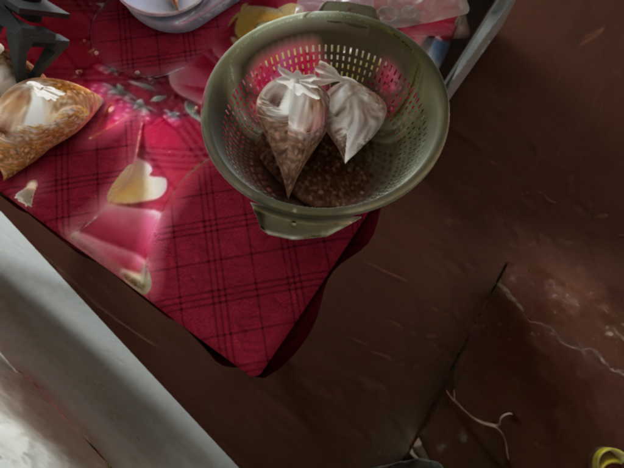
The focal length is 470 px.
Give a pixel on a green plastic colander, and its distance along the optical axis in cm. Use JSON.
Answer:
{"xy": [348, 27], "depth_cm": 54.4}

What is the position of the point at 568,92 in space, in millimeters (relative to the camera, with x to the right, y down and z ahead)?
(798, -440, 1456)

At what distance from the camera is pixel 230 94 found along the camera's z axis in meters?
0.537

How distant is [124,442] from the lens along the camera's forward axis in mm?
693

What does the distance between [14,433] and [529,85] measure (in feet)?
5.060

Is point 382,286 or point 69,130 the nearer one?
point 69,130

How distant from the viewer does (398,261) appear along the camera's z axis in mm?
1281

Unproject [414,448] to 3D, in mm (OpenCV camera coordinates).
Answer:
(247, 520, 1134)

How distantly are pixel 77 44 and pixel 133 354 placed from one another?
803 millimetres

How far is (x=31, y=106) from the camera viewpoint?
520 mm

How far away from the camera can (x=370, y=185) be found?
0.553 meters

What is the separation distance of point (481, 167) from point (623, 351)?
60.7 cm

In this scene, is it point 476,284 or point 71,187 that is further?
point 476,284

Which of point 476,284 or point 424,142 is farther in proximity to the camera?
point 476,284

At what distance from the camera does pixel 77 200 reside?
22.21 inches

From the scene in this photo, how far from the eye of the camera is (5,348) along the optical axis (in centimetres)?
63.0

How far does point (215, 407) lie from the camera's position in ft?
3.805

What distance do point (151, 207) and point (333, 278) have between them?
0.761 meters

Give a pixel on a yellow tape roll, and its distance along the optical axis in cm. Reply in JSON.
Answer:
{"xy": [595, 455], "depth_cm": 111.2}
